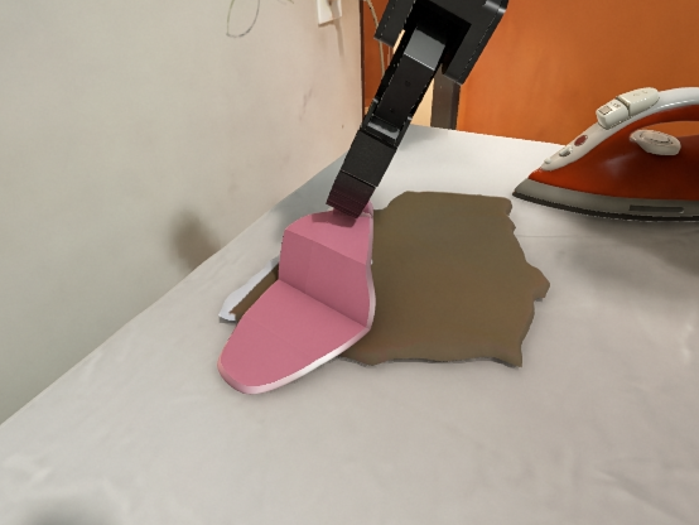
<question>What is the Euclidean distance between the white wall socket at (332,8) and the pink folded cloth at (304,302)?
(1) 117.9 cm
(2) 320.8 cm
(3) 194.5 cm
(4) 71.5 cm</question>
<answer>4</answer>
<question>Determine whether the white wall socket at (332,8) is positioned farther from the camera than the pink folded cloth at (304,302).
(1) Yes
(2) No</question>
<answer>1</answer>
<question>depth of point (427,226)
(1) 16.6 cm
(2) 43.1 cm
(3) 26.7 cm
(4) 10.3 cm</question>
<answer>2</answer>
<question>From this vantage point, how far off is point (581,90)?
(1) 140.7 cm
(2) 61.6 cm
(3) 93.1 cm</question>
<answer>1</answer>
